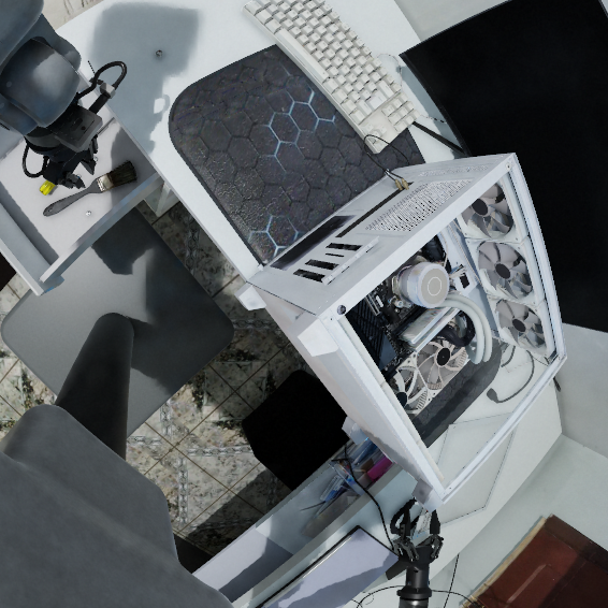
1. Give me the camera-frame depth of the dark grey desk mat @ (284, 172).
Approx. 23.2 inches
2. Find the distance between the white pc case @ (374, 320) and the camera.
Approx. 22.2 inches
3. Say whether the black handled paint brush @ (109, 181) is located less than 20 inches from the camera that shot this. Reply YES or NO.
NO
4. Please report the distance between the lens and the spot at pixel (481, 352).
Approx. 19.9 inches
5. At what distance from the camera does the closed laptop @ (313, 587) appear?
Approx. 29.9 inches
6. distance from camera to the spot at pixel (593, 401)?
Approx. 36.3 inches
